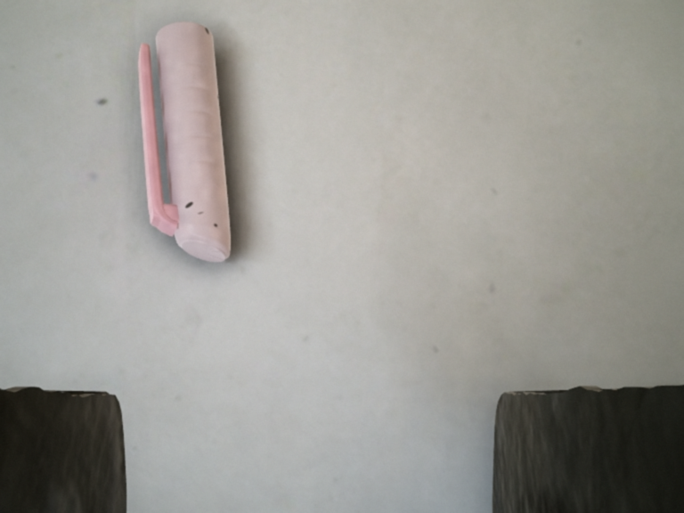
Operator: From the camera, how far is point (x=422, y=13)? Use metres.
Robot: About 0.183 m
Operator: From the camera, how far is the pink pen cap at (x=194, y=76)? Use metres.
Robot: About 0.161 m
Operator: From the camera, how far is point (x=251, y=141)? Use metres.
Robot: About 0.172 m
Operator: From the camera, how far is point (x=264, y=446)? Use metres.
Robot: About 0.151 m
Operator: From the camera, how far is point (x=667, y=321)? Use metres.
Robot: About 0.161 m
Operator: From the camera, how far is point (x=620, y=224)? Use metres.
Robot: About 0.167 m
